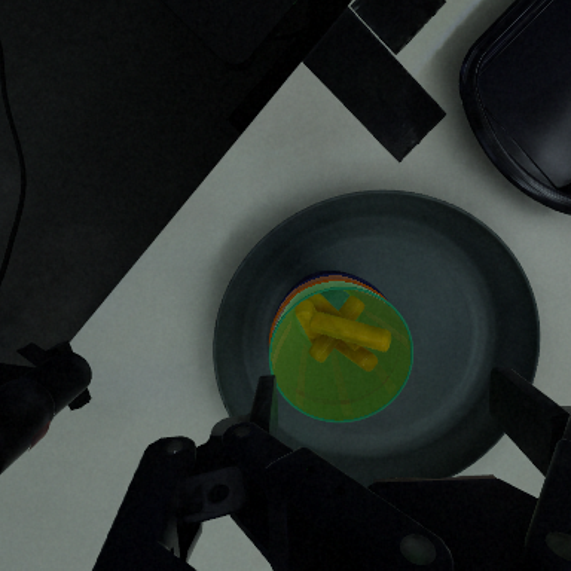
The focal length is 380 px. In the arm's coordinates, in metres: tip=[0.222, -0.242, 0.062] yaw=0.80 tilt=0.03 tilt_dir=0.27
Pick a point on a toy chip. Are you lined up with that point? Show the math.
Toy chip: at (315, 323)
Spot straight below the gripper: (353, 331)
Error right in the image ≈ -0.022 m
Error up in the image ≈ 0.002 m
Image right, in the arm's axes = (cos(yaw), sin(yaw)) = (cos(0.80), sin(0.80)) = (0.697, 0.717)
Image up, in the arm's axes = (-sin(yaw), cos(yaw)) = (-0.717, 0.697)
Move = error right * image right + error up * image up = -0.022 * (0.697, 0.717) + 0.002 * (-0.717, 0.697) = (-0.017, -0.014) m
Target = tip + move = (0.222, -0.242) + (-0.017, -0.014) = (0.205, -0.256) m
Length of the move = sqrt((-0.017)^2 + (-0.014)^2) = 0.022 m
Lined up (within 0.02 m)? 0.022 >= 0.02, so no
